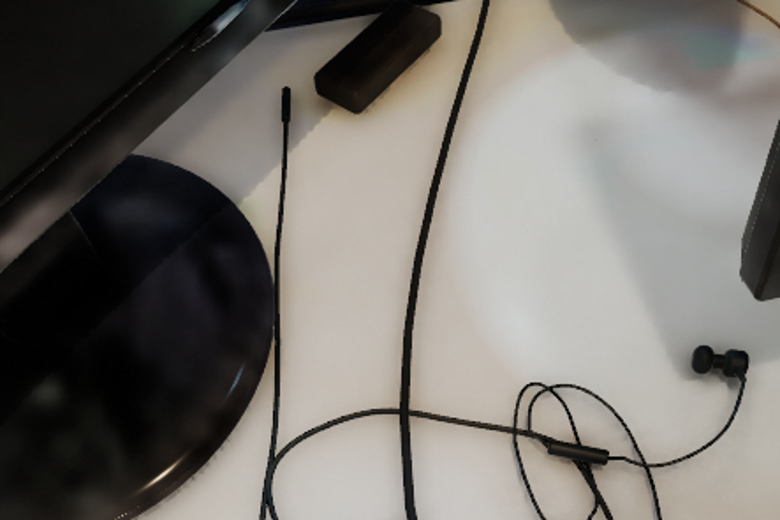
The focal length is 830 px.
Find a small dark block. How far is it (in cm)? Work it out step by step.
Location: (421, 29)
Edge pixels: (359, 35), (399, 77)
Apparent size = √((399 − 359)² + (77 − 35)²) = 58 px
True size ≈ 3.3 cm
Distance = focal length × true size / apparent size = 830 × 3.3 / 58 = 47.2 cm
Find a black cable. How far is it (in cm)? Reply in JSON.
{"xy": [405, 356], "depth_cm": 37.1}
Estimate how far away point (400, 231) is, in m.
0.416
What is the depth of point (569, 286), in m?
0.393
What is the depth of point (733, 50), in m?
0.464
